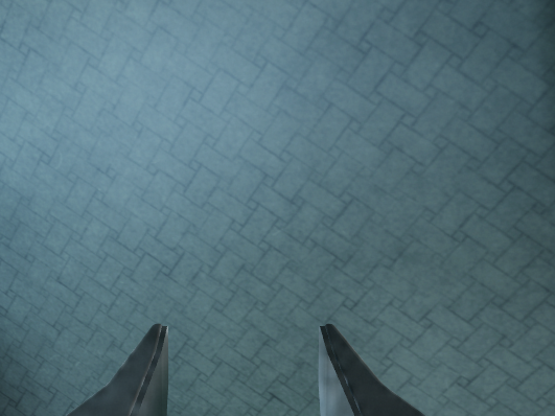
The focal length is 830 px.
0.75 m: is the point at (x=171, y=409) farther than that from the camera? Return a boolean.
false

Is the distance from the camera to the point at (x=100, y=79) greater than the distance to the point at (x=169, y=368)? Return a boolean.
false

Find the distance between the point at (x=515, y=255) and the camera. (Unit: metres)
0.239 m or so.

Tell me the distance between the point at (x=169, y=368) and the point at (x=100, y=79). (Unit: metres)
Just about 0.110 m.

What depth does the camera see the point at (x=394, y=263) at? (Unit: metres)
It's roughly 0.252 m from the lens.

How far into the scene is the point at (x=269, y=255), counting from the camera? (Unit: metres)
0.263 m or so.

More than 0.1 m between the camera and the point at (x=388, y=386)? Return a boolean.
true

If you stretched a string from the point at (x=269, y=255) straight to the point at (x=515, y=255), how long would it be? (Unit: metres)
I get 0.074 m.

